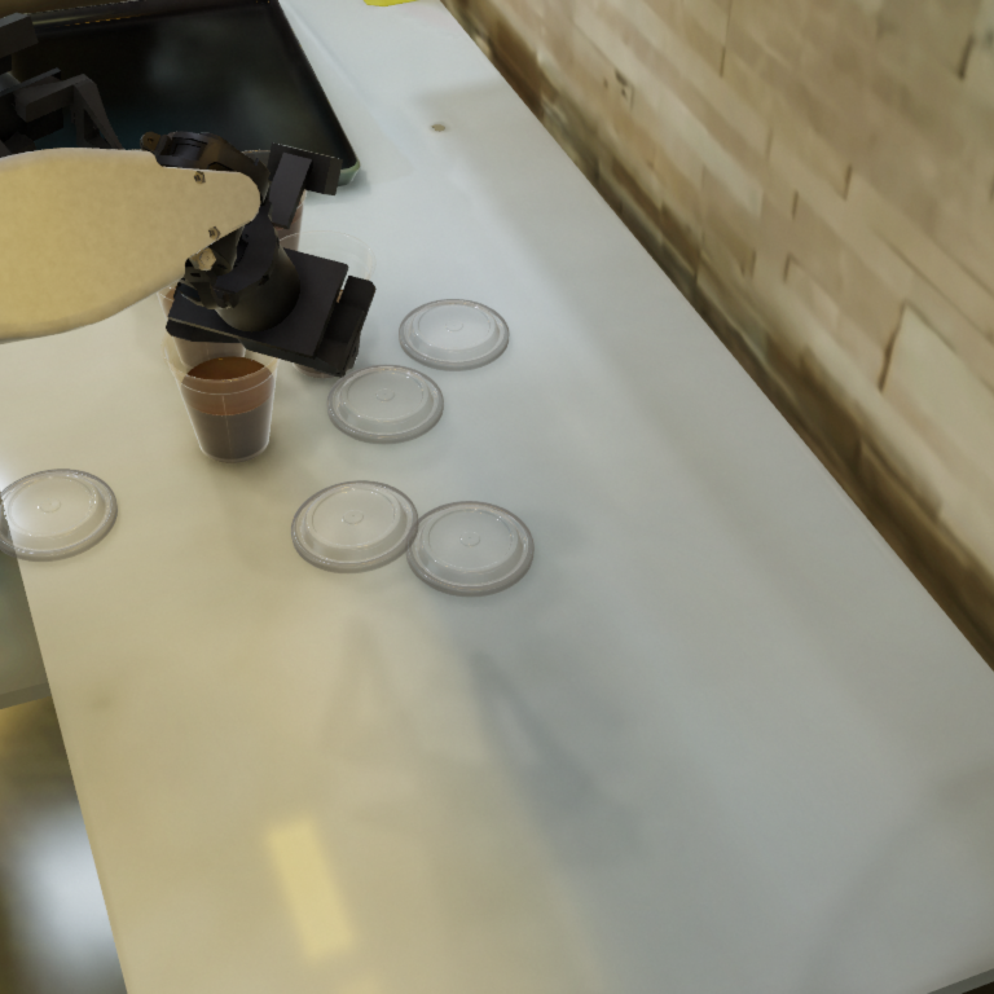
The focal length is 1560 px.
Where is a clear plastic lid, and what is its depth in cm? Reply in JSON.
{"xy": [359, 545], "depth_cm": 111.5}
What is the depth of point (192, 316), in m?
1.00
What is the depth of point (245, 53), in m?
1.67
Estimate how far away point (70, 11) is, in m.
1.70
